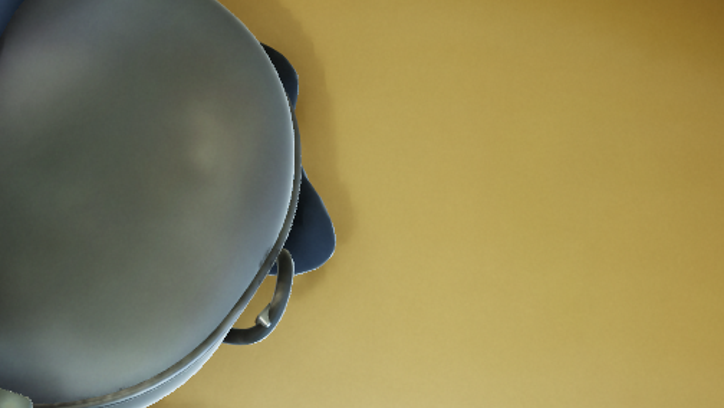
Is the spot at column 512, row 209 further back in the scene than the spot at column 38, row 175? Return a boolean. true
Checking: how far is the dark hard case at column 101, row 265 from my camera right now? about 59.5 cm
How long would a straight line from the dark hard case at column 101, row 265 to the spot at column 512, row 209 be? about 26.8 cm
